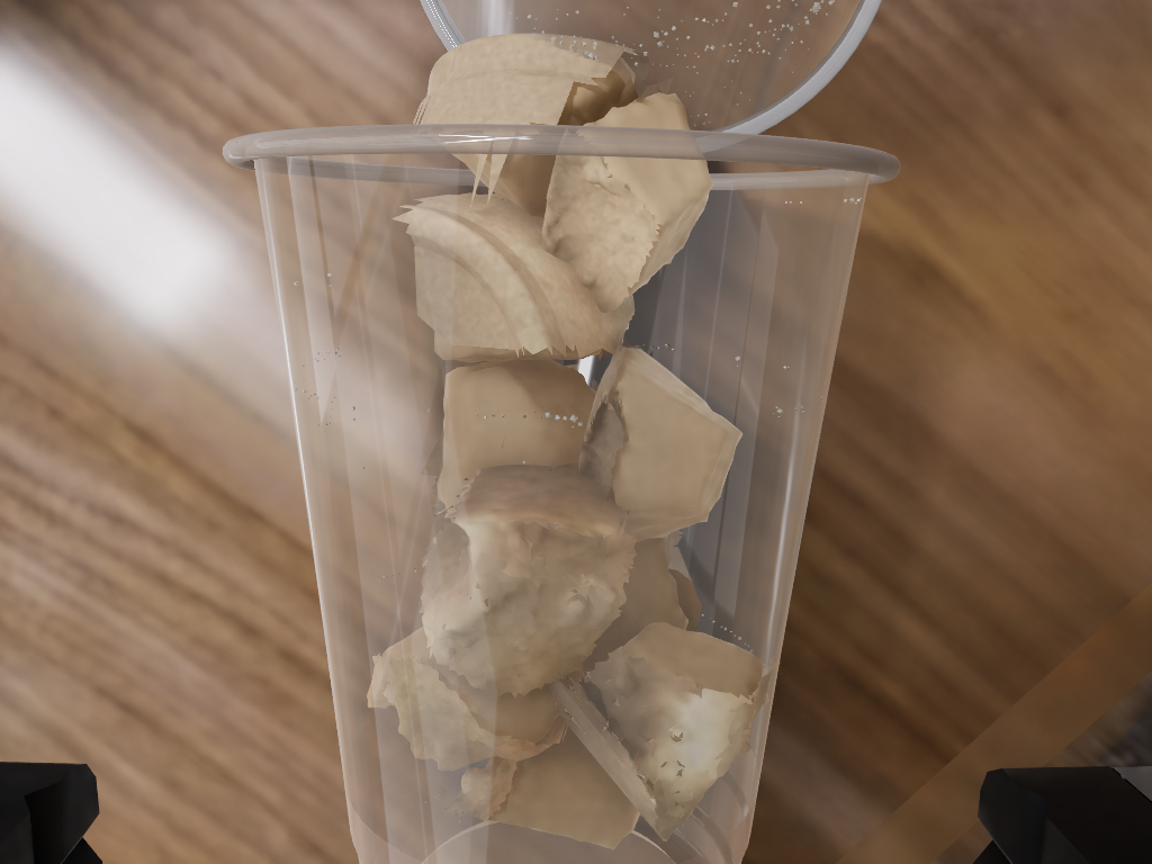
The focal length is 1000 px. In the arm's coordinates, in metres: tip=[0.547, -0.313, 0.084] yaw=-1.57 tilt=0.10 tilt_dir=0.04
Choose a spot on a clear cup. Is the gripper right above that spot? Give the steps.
Clear cup: pixel (569, 488)
Where the gripper would land: (544, 697)
Gap right in the picture ≈ 0.002 m
Gap up in the picture ≈ 0.027 m
Picture right, in the arm's axes = (cos(yaw), sin(yaw)) = (cos(-1.57), sin(-1.57)) = (0.001, -1.000)
Picture up, in the arm's axes = (-sin(yaw), cos(yaw)) = (1.000, 0.001)
Move = gap right × picture right + gap up × picture up = 0.002 × (0.001, -1.000) + 0.027 × (1.000, 0.001) = (0.027, -0.002) m
Target = tip + move = (0.547, -0.313) + (0.027, -0.002) = (0.574, -0.315) m
Distance to move = √(0.027² + (-0.002)²) = 0.027 m
Lined up (within 0.02 m)? 0.027 ≥ 0.02, so no
